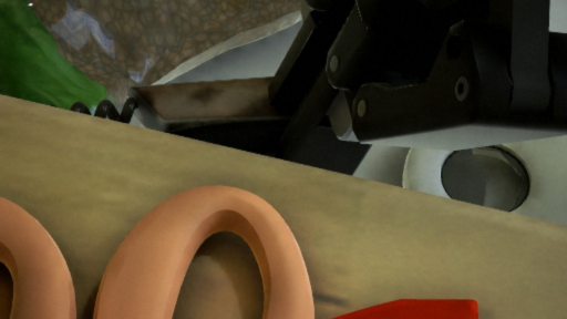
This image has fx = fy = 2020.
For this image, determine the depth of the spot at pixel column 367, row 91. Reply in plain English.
Maybe 46.5 cm.
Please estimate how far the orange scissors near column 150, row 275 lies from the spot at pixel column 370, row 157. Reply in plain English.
Best guess: 27.5 cm.
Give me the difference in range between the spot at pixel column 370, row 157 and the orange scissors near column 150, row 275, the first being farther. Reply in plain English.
The gap is 26.9 cm.
